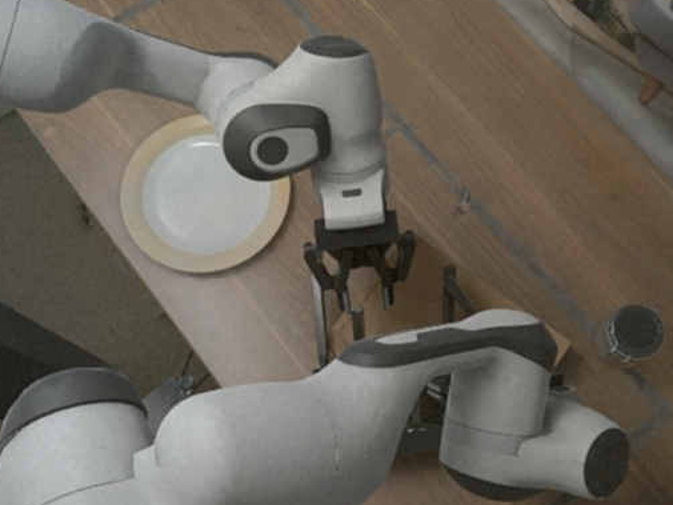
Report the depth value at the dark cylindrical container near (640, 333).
1.14 meters
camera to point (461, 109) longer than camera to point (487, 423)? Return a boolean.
True
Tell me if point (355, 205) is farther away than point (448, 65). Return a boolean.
False
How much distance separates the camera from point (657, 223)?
1.28 meters
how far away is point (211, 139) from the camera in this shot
1.36 meters
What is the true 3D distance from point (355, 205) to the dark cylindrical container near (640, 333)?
0.49 meters
